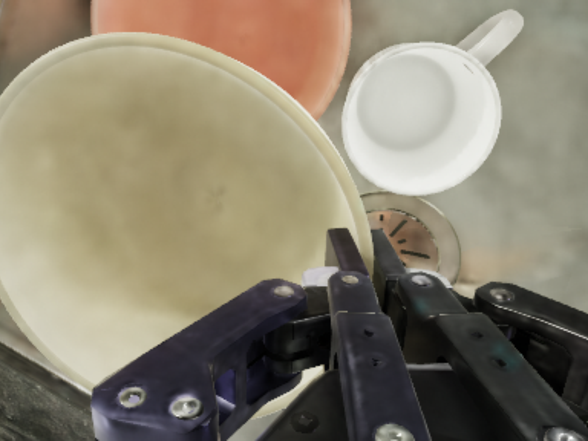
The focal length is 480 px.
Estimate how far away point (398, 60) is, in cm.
31.6
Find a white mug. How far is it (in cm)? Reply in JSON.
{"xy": [429, 144], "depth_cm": 32.3}
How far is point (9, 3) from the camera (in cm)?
22.9
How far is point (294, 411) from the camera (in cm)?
8.6
